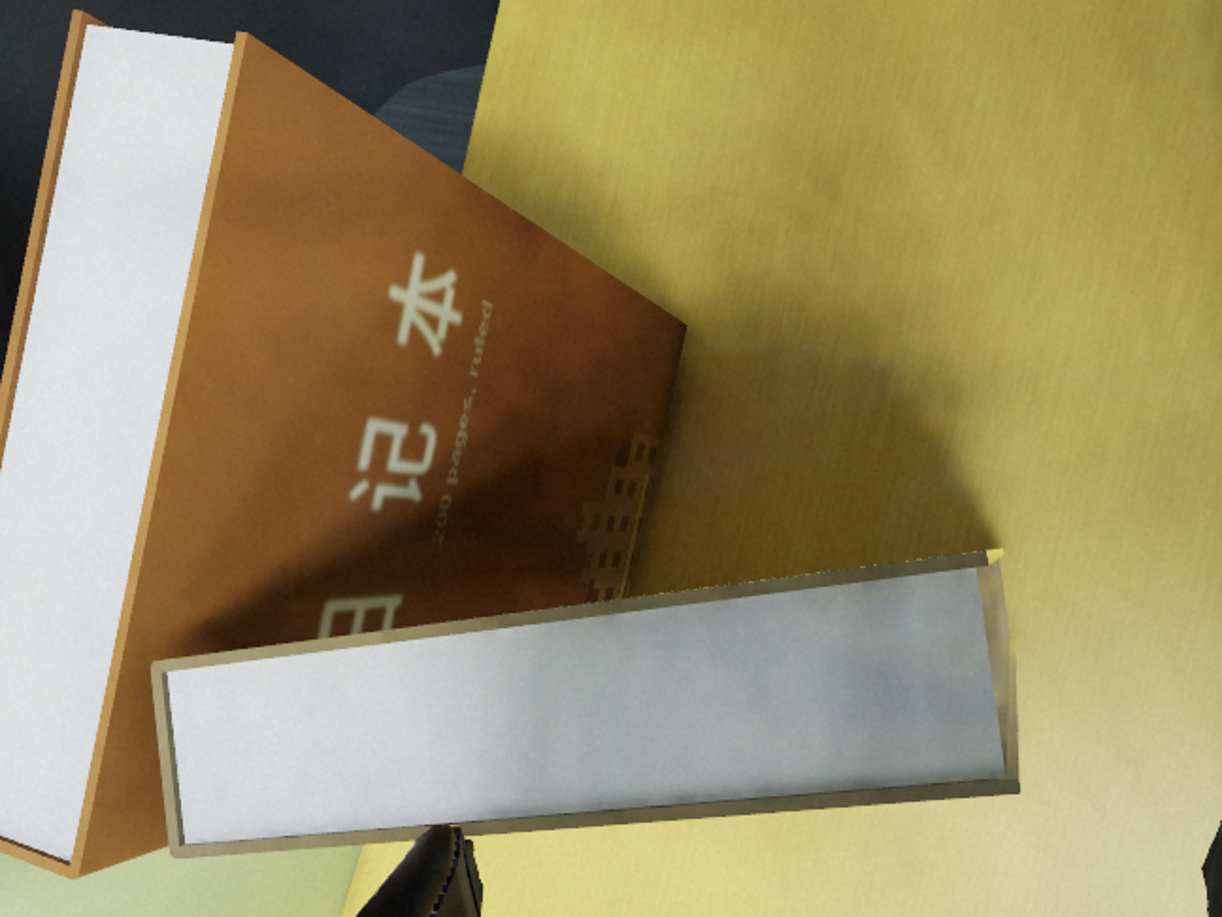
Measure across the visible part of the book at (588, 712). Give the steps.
Physical size: about 3.8 cm
Endpoints: (577, 603), (601, 826)
Apparent size = sqrt((601 - 577)^2 + (826 - 603)^2) = 224 px
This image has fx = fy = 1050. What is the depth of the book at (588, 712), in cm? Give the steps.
Distance = focal length * physical size / apparent size = 1050 * 3.8 / 224 = 17.8 cm
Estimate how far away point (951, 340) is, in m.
0.430
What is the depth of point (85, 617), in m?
0.207
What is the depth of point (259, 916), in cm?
43.3
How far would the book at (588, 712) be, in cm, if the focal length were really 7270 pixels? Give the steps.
Distance = focal length * physical size / apparent size = 7270 * 3.8 / 224 = 123.3 cm
